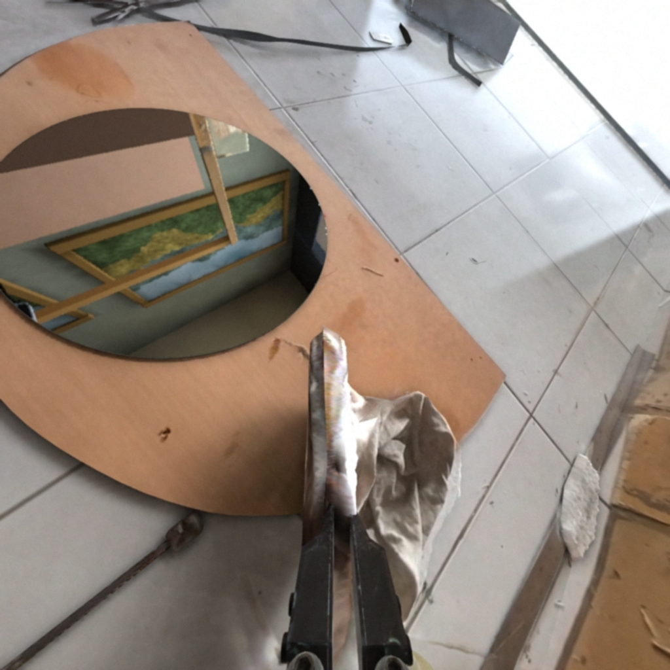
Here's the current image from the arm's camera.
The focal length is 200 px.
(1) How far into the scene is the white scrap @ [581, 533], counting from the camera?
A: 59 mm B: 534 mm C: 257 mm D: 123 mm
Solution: C
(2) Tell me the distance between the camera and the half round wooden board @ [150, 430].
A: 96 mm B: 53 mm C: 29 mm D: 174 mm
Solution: D
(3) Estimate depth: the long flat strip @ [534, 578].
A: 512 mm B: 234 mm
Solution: B
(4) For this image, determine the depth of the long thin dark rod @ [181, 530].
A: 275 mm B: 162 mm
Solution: B
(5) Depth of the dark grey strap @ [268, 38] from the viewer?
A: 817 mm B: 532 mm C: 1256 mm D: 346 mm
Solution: D
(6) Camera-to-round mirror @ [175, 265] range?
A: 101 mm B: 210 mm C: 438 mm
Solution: B
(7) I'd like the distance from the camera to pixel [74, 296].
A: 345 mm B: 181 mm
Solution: B
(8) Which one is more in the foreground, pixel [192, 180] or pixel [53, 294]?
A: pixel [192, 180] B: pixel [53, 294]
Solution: B
